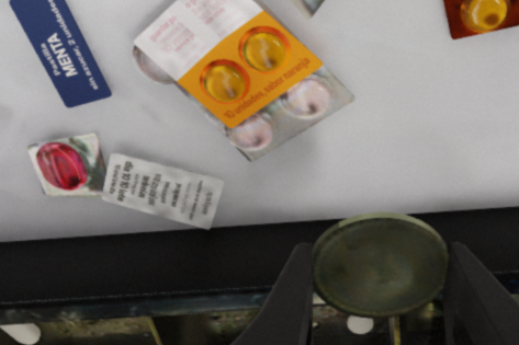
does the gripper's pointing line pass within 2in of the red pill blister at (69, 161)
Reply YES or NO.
NO
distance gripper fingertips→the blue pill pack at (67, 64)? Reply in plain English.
Roughly 3.7in.
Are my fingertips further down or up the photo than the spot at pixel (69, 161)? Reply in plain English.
In the photo, the fingertips appear further down.
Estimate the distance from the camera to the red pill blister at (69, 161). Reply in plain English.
It's 7.5in away.
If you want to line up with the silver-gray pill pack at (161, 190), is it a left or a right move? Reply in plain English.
That's left.
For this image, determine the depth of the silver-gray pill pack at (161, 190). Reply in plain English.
Maybe 7.9in.
